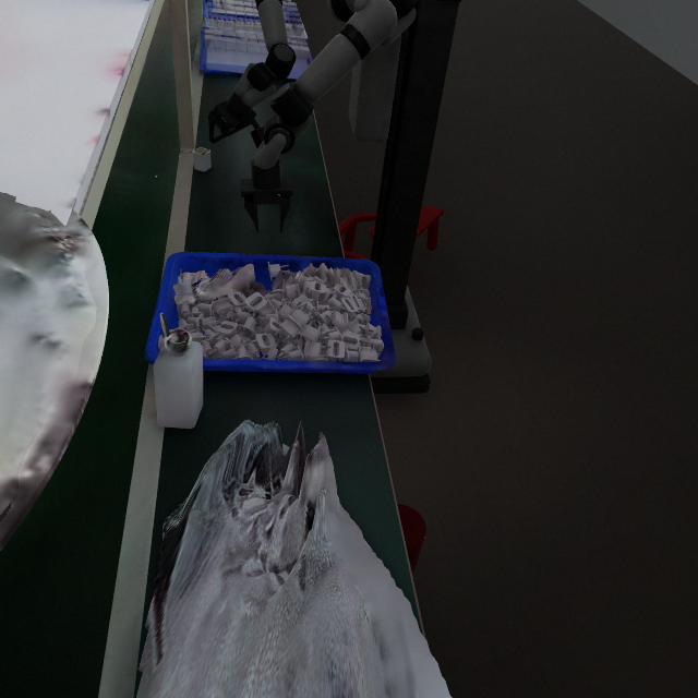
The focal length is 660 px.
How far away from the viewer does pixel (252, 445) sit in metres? 1.01
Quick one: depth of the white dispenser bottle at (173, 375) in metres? 0.98
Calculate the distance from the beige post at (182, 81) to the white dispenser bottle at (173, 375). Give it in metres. 1.04
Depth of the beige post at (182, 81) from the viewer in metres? 1.70
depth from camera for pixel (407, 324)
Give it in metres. 2.27
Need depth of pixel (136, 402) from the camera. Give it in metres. 1.10
